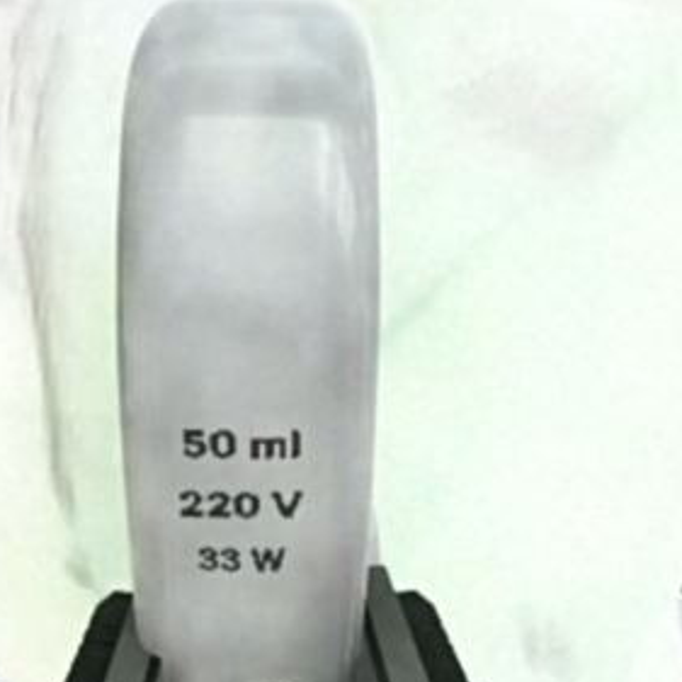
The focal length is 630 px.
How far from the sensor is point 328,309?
70 mm

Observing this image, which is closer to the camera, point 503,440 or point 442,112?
point 442,112

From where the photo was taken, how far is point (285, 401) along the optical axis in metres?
0.071

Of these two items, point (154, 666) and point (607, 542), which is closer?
point (154, 666)

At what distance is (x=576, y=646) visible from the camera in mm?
264

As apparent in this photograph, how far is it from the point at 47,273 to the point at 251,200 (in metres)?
0.156

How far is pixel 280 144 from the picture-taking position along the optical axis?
0.218 feet

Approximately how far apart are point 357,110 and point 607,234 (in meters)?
0.179

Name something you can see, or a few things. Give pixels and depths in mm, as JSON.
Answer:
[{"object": "white handheld appliance", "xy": [270, 161], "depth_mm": 67}]

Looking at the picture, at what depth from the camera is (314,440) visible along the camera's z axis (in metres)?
0.073

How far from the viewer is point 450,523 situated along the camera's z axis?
23.6cm

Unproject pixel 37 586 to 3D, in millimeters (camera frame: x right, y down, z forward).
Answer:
(-116, 106, 222)

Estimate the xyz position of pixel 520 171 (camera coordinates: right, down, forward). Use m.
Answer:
(0.064, -0.057, 0.208)

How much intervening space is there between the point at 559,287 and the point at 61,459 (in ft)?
0.623

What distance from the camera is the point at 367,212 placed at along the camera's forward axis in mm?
71

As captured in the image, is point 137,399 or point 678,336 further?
point 678,336

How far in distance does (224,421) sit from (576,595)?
245 mm

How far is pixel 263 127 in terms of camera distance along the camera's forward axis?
0.066m
